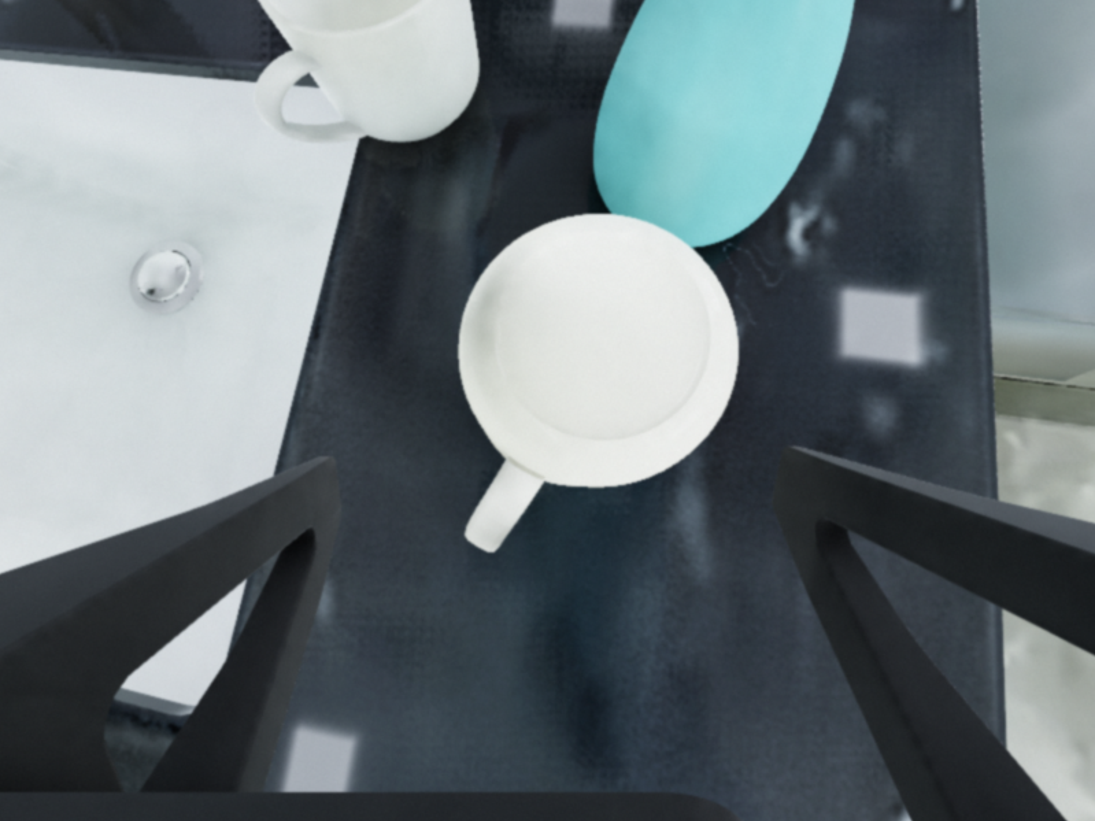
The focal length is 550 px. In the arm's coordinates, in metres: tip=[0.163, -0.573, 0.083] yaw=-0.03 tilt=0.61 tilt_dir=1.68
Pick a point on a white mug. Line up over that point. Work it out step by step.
White mug: at (607, 352)
Where the gripper would land: (556, 477)
Error right in the image ≈ 0.014 m
Error up in the image ≈ 0.031 m
Image right, in the arm's axes = (cos(yaw), sin(yaw)) = (cos(-0.03), sin(-0.03)) = (1.000, -0.030)
Image up, in the arm's axes = (-sin(yaw), cos(yaw)) = (0.030, 1.000)
Move = error right * image right + error up * image up = 0.014 * (1.000, -0.030) + 0.031 * (0.030, 1.000) = (0.015, 0.031) m
Target = tip + move = (0.163, -0.573) + (0.015, 0.031) = (0.178, -0.542) m
Distance to move = sqrt(0.015^2 + 0.031^2) = 0.034 m
Lined up already (within 0.02 m)? 0.034 >= 0.02, so no
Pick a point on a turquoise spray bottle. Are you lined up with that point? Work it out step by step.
Turquoise spray bottle: at (713, 155)
Where the gripper would land: (556, 477)
Error right in the image ≈ 0.054 m
Error up in the image ≈ 0.102 m
Image right, in the arm's axes = (cos(yaw), sin(yaw)) = (cos(-0.03), sin(-0.03)) = (1.000, -0.030)
Image up, in the arm's axes = (-sin(yaw), cos(yaw)) = (0.030, 1.000)
Move = error right * image right + error up * image up = 0.054 * (1.000, -0.030) + 0.102 * (0.030, 1.000) = (0.057, 0.100) m
Target = tip + move = (0.163, -0.573) + (0.057, 0.100) = (0.220, -0.473) m
Distance to move = sqrt(0.057^2 + 0.100^2) = 0.115 m
Lined up (within 0.02 m)? 0.115 >= 0.02, so no
